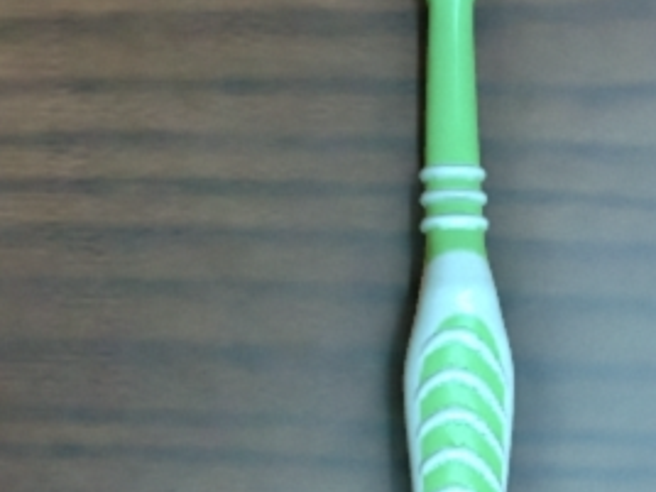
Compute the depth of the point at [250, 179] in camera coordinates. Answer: approximately 24.5 cm
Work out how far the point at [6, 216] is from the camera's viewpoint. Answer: approximately 24.6 cm
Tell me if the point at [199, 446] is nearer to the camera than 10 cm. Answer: no
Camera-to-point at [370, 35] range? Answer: approximately 24.8 cm
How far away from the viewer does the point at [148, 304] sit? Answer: approximately 24.3 cm
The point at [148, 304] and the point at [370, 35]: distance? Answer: approximately 4.6 cm
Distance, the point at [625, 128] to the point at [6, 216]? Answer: approximately 8.2 cm
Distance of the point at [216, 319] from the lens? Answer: approximately 24.3 cm
